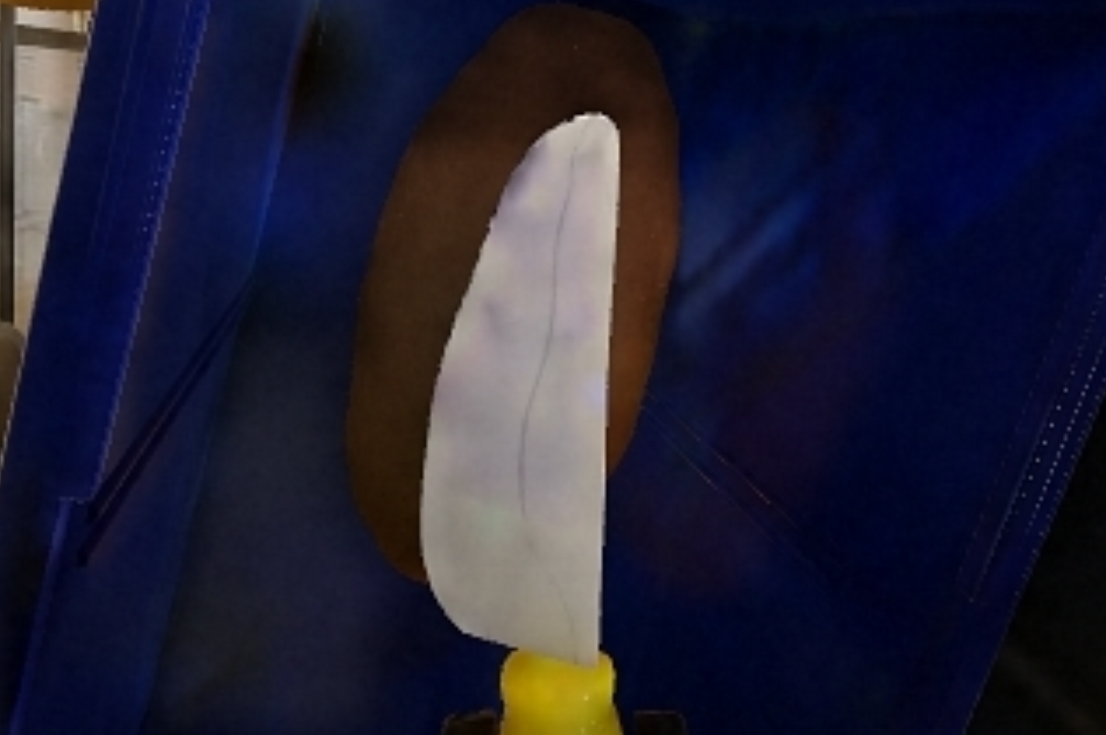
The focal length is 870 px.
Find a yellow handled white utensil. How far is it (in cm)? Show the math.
Pixel: (519, 390)
Edge pixels: (420, 501), (605, 497)
Size in the image = √((605 - 420)² + (501 - 497)²) = 185 px
Actual size ≈ 2.6 cm
Distance from the camera = focal length × actual size / size in the image = 870 × 2.6 / 185 = 12.2 cm
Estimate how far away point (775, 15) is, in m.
0.195
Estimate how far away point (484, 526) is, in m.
0.123
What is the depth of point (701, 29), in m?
0.230
